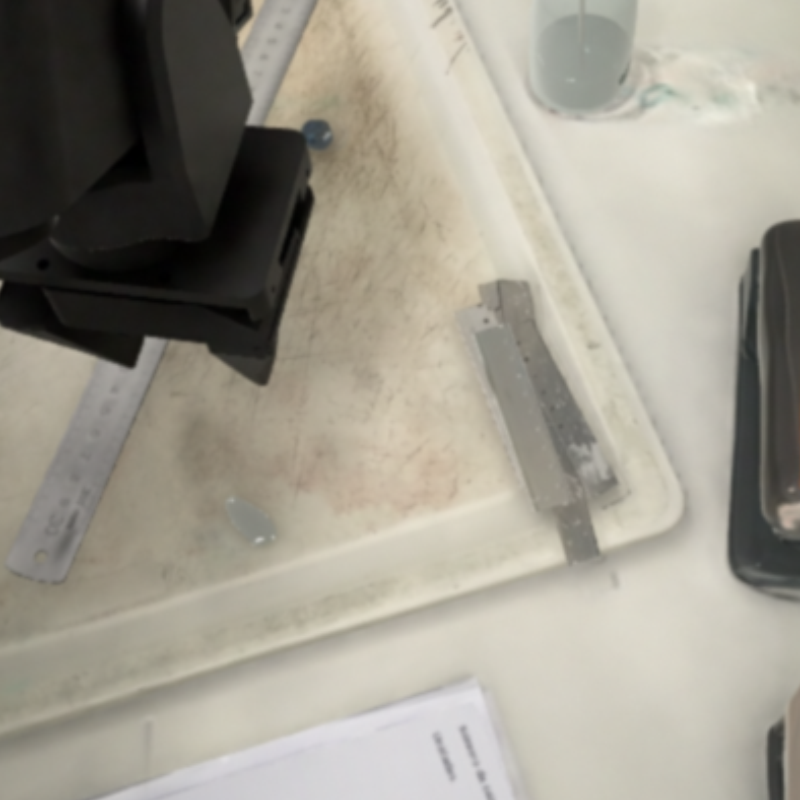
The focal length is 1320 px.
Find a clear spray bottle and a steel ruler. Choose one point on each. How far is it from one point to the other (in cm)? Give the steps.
Clear spray bottle: pixel (573, 41), depth ~ 53.4 cm
Steel ruler: pixel (72, 482), depth ~ 50.6 cm
Offset in the image plane ~ 26.4 cm
Depth offset = 53.4 - 50.6 = 2.8 cm
Total distance = sqrt(offset in the image plane**2 + depth offset**2) = sqrt(26.4**2 + 2.8**2) = 26.5 cm
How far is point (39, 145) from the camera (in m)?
0.292
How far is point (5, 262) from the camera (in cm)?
40.8
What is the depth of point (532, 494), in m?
0.473
